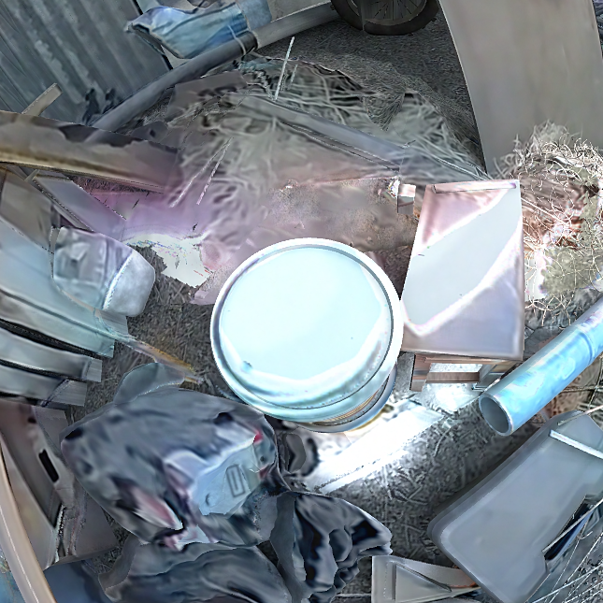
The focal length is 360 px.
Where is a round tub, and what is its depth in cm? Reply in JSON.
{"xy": [310, 326], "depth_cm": 35.1}
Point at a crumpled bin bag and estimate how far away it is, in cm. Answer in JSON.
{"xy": [343, 534], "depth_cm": 46.5}
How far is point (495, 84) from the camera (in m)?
0.547
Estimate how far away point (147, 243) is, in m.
0.787
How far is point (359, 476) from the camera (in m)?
0.602
